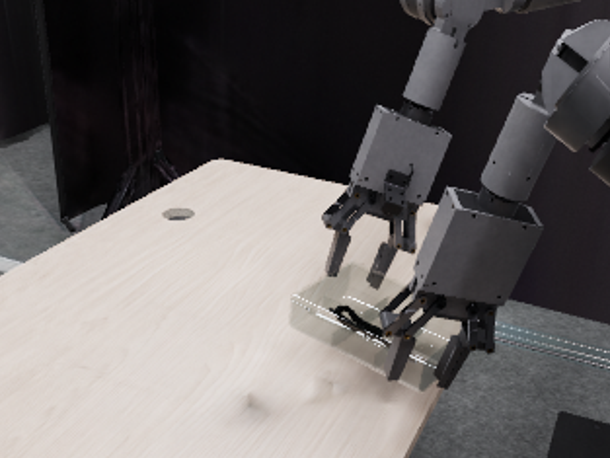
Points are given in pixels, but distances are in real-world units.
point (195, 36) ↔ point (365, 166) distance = 1.73m
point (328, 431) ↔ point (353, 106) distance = 1.64m
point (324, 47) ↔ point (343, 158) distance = 0.34m
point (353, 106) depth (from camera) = 2.31m
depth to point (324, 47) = 2.31m
